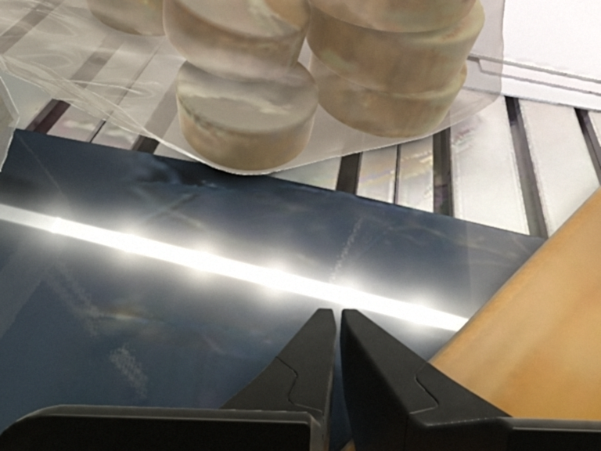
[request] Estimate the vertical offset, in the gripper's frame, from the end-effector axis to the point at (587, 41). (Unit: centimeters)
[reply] up 9.9
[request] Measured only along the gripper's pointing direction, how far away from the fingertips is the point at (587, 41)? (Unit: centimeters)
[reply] 17.9
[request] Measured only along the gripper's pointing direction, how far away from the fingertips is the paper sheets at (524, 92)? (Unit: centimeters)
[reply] 13.1
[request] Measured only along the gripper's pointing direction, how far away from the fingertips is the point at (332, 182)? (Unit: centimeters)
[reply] 6.0
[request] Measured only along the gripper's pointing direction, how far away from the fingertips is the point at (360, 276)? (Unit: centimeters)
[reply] 2.7
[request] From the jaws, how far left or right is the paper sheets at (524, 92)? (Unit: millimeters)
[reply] right 109
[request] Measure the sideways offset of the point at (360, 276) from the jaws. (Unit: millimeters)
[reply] right 10
